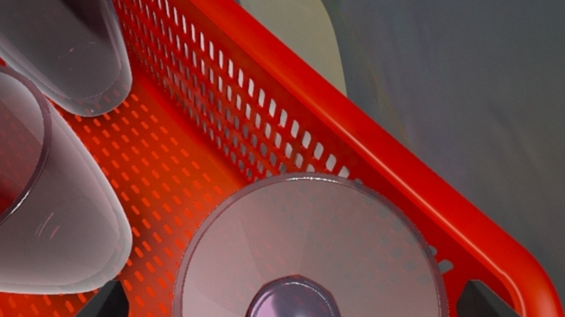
Operator: What depth does the camera see the point at (130, 110) at? No need to be exact. Answer in a sentence.
Robot: The depth is 29 cm.
Operator: closer to camera: the point at (203, 98) or the point at (470, 212)? Answer in a sentence.
Robot: That's the point at (470, 212).
Operator: Given the point at (187, 12) and the point at (131, 155), return the one closer to the camera. Answer in a sentence.
Robot: That would be the point at (187, 12).
Operator: Distance of the point at (216, 110) from camera < 10 cm?
Robot: No
Operator: Distance between the point at (203, 98) and the point at (163, 50) please
No need to be exact. Tell me briefly.
Robot: Close to 4 cm.
Operator: distance camera the point at (163, 50)
No need to be exact. Answer in a sentence.
Robot: That's 24 cm.
